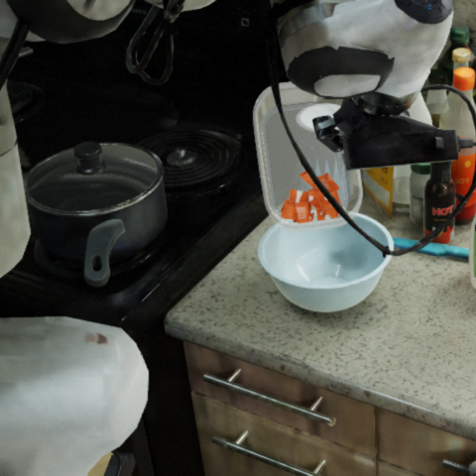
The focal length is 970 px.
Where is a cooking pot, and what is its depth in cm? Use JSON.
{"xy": [150, 214], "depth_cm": 135.2}
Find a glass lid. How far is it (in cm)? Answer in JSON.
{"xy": [138, 170], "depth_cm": 136.2}
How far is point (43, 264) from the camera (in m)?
1.368
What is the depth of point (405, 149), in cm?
111.2
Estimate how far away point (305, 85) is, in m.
1.009
